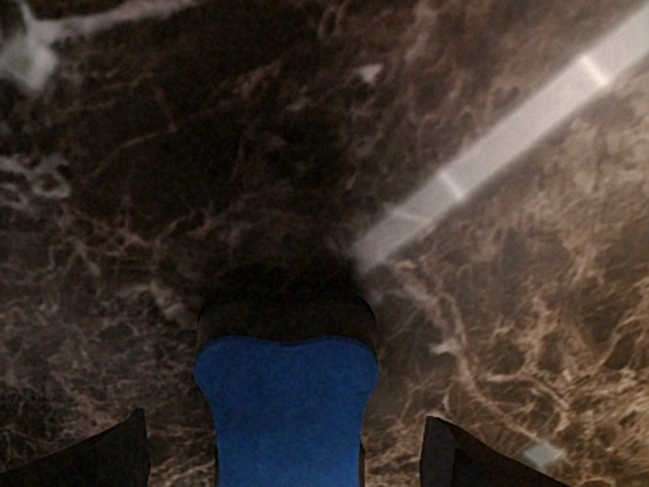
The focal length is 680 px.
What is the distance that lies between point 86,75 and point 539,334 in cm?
11.5

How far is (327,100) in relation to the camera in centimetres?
12.7

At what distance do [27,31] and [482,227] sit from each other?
0.10 m

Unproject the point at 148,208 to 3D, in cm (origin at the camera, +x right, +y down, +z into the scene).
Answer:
(-3.6, -0.7, 14.1)

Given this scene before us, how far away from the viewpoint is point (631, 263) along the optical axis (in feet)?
0.49

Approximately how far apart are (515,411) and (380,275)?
0.06 m

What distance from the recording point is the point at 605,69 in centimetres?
12.4

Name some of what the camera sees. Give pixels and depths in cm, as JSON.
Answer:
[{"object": "blue eraser", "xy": [264, 384], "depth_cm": 14.7}]

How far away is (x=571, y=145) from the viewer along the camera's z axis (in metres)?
0.13

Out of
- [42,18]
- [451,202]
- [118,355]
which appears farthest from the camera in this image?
[118,355]

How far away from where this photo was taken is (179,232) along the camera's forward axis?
144mm

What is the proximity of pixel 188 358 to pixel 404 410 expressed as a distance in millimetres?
58

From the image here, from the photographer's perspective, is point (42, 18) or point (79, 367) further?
point (79, 367)

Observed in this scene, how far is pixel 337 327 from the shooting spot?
14.3 centimetres

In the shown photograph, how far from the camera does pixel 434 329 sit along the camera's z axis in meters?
0.16

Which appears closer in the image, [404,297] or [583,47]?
[583,47]

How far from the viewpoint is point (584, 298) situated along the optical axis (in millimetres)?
157

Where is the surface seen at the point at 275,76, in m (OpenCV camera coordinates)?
(-0.009, -0.030, 0.124)
